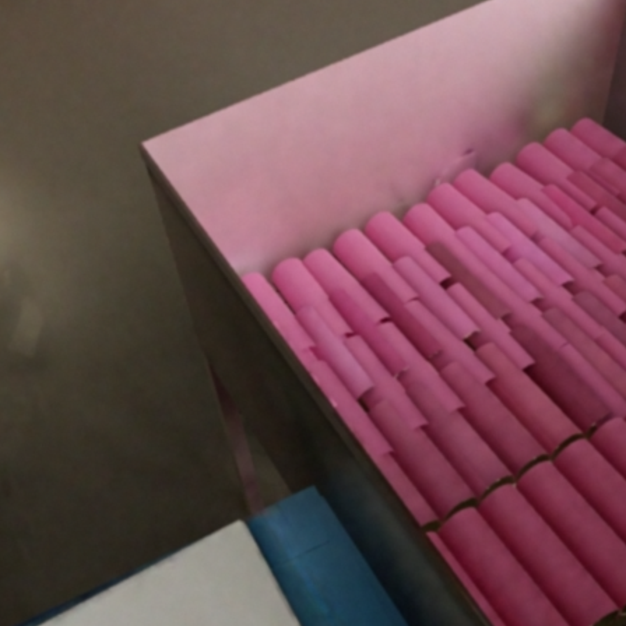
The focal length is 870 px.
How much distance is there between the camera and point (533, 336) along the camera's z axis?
117.0 centimetres

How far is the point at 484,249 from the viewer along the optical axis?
1.276 metres

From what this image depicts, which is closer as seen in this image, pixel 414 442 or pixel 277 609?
pixel 277 609

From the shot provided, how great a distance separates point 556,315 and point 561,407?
0.140 m

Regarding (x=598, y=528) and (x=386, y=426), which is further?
(x=386, y=426)

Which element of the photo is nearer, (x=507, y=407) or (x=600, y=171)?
(x=507, y=407)

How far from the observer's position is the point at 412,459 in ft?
3.499

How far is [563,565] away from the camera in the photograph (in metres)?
0.916

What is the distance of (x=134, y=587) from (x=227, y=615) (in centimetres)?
10.1

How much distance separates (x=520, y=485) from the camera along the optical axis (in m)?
0.995

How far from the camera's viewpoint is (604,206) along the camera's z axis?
4.319 ft

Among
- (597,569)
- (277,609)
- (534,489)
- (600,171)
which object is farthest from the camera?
(600,171)

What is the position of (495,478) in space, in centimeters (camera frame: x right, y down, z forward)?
(21.6, 19.6, 103.7)

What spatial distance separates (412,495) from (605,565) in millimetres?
226

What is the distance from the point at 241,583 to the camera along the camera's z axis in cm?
88.3

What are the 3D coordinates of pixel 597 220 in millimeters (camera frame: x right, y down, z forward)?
(425, -139, 1305)

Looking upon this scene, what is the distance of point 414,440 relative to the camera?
1079 mm

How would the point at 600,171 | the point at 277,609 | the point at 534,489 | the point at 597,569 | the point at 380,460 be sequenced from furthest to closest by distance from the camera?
the point at 600,171, the point at 380,460, the point at 534,489, the point at 597,569, the point at 277,609

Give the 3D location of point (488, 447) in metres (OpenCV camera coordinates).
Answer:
(0.216, 0.166, 1.076)

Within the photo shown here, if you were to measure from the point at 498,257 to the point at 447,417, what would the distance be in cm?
28.8

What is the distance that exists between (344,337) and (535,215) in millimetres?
360

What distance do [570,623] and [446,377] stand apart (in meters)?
0.349

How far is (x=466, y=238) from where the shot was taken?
1.295m
